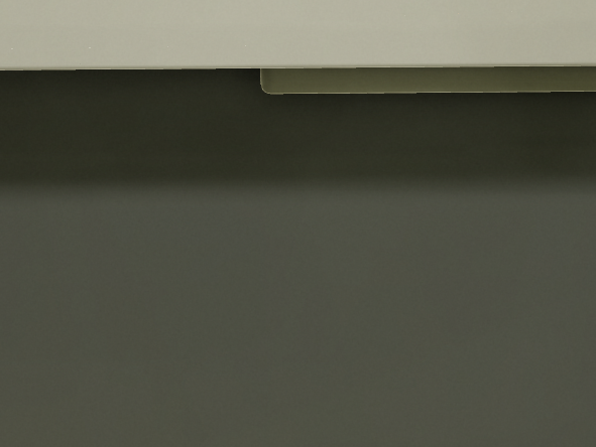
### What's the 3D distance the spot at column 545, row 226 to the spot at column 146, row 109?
97 millimetres.

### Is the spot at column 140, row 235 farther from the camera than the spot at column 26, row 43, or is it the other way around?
The spot at column 140, row 235.

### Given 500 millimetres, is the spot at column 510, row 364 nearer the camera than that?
Yes.

